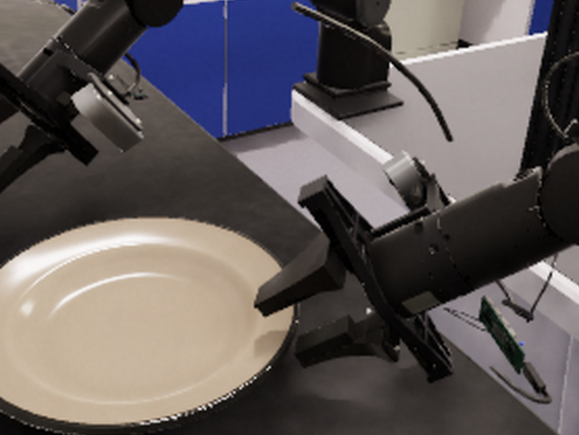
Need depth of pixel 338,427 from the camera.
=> Roughly 557 mm.
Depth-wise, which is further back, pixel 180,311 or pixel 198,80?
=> Pixel 198,80.
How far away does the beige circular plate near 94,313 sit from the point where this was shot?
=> Roughly 607 mm.
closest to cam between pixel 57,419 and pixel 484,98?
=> Pixel 57,419.
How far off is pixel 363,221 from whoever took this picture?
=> Roughly 529 mm.
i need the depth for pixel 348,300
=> Roughly 673 mm.
